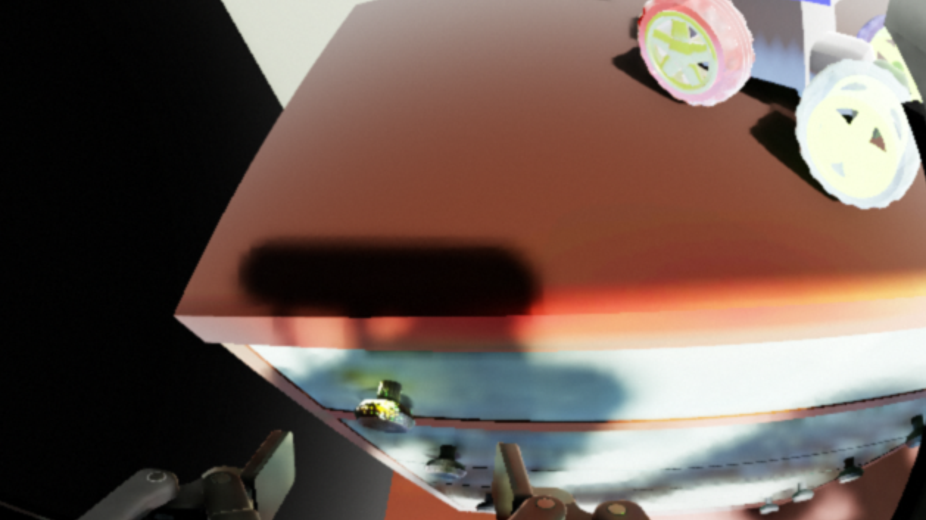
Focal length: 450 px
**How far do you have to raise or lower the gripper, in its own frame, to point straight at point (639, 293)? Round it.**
Up 0.06 meters

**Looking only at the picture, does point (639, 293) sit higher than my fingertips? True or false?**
True

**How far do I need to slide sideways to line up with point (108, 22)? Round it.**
Left 0.28 meters

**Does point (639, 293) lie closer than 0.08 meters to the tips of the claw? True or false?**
False

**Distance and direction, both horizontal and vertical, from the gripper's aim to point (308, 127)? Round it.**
Left 0.08 meters / up 0.16 meters

